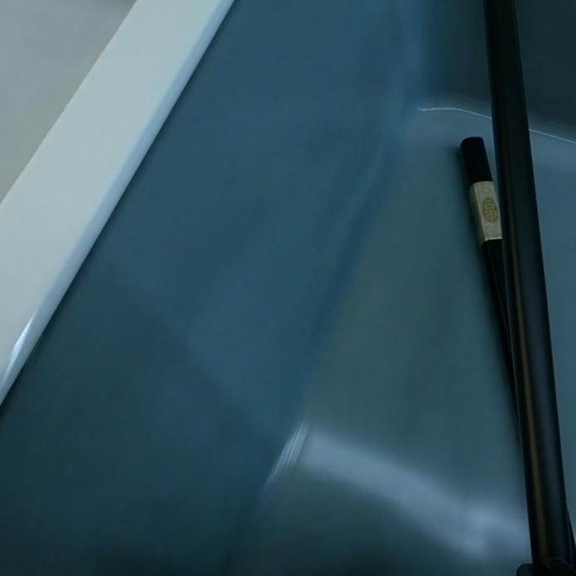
What's the distance from my viewpoint to the spot at pixel <176, 367>?
Answer:
Around 0.110 m
Who's farther from the camera here, the spot at pixel <565, 211> or the spot at pixel <191, 553>?
Answer:
The spot at pixel <565, 211>
For the log: distance between the spot at pixel <333, 303> and the spot at pixel <176, 367>?
Answer:
Around 0.070 m
What's the distance to the spot at pixel <328, 423> from the camera position?
Answer:
Around 0.160 m
How far back from the lens is the spot at pixel <330, 217>?
Answer:
Around 0.158 m
